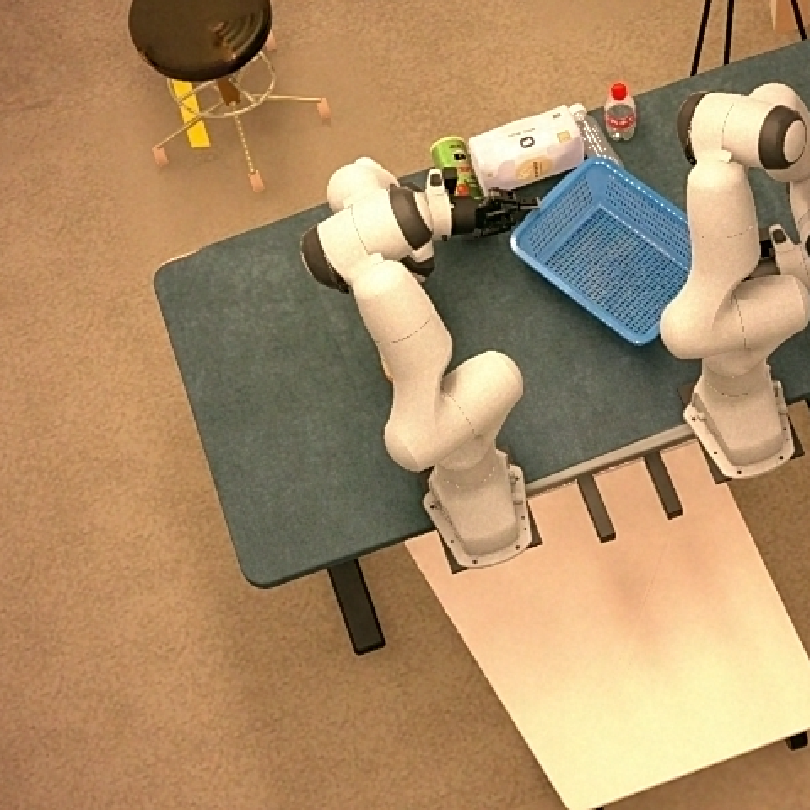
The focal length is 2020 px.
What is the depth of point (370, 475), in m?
3.682
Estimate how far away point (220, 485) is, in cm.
369.1
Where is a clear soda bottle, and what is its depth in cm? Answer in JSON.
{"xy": [616, 125], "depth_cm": 389.8}
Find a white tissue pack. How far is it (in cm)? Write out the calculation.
Position in the image: (537, 147)
Endpoints: (517, 121), (537, 180)
Size in the image = √((537 - 517)² + (180 - 121)²) = 62 px
True size ≈ 12.4 cm
Depth = focal length × true size / size in the image = 2020 × 12.4 / 62 = 404.0 cm
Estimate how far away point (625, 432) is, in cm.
368.8
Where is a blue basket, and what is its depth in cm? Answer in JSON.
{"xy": [599, 171], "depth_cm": 383.3}
